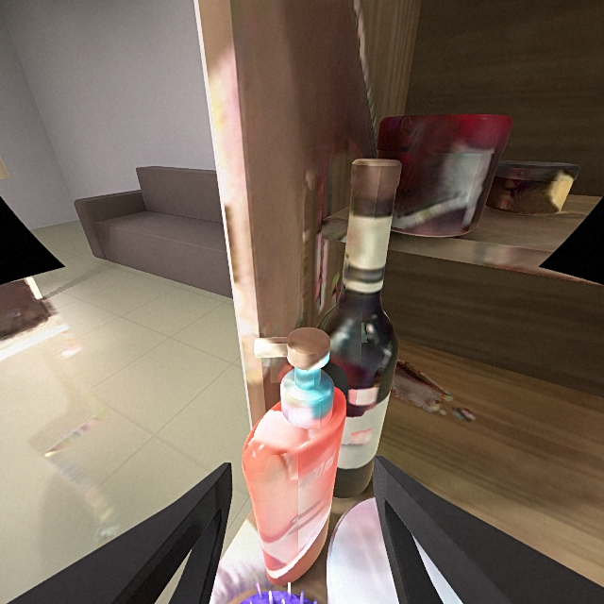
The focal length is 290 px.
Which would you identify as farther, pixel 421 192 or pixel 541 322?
pixel 541 322

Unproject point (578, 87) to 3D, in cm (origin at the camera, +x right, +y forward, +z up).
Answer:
(27.7, 28.7, 21.6)

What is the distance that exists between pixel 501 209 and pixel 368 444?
23.1 centimetres

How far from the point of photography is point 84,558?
55mm

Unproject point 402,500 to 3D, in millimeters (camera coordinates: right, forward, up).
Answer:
(28, 80, -55)

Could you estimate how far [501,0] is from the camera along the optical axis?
286 millimetres

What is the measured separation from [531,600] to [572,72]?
1.426ft

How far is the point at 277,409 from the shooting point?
0.543 feet

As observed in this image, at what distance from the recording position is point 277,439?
0.149 metres

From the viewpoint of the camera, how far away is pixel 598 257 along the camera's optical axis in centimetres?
1.4

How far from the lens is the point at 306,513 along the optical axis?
0.182 m

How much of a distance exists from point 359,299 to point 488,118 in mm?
119

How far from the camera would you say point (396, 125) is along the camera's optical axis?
165 millimetres

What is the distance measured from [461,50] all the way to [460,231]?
0.921ft

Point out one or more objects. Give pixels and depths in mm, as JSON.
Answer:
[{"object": "small round jar", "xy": [539, 197], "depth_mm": 225}, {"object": "pump bottle", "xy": [278, 443], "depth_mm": 148}]

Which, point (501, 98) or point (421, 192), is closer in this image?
point (421, 192)

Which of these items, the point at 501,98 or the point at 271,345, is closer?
the point at 271,345

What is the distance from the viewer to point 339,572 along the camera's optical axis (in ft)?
0.627
